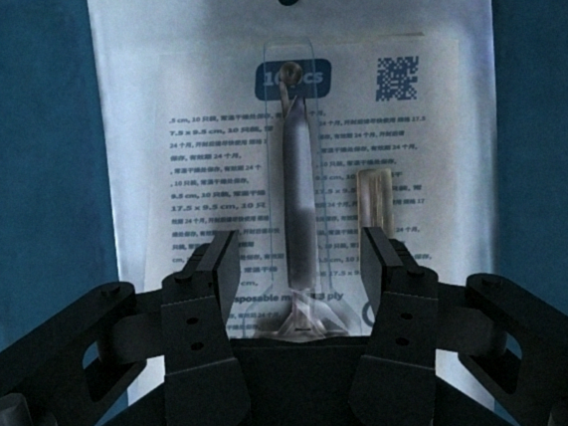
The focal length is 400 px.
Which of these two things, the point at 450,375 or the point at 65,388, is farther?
the point at 450,375

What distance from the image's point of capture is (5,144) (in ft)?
0.59

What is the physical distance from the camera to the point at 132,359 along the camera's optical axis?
0.11 meters

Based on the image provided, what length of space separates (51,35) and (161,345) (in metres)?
0.15

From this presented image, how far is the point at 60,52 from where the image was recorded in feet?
0.58

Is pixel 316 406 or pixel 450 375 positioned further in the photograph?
pixel 450 375

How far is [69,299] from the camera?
0.18 metres

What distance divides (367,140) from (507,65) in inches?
2.74

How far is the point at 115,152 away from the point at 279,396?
141mm

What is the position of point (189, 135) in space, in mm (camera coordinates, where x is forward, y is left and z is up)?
(170, 39, 32)

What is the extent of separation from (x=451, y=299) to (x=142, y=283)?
130mm

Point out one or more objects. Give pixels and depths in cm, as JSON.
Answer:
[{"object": "razor blister pack", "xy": [319, 313], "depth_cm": 15.5}]

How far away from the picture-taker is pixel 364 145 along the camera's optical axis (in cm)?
16.5

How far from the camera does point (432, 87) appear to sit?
162 mm

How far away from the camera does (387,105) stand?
6.43 inches

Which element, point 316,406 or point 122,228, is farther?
point 122,228

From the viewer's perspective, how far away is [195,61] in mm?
168

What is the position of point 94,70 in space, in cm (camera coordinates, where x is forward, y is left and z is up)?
(17.7, 8.2, 6.2)
